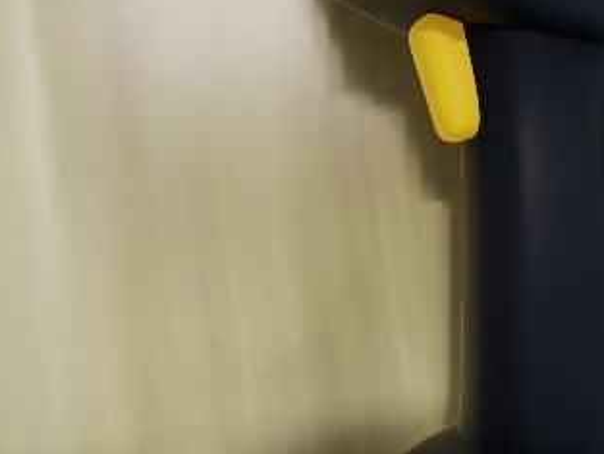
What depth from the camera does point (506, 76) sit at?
160 millimetres

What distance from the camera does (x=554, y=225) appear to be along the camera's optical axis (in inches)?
6.28

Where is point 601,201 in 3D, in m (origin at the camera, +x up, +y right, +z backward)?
(0.005, 0.061, -0.161)

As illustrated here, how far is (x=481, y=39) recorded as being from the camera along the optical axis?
16.1 centimetres

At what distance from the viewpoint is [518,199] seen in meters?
0.160

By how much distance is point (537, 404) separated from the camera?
0.526ft

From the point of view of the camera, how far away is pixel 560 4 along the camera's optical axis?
15.0 cm

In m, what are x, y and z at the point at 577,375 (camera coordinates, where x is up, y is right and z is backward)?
(-0.030, 0.056, -0.160)

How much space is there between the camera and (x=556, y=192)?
16.0 cm

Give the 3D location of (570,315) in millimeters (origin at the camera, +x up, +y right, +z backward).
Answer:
(-18, 54, -160)

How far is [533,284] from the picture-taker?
0.160 metres

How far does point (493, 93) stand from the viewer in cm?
16.2
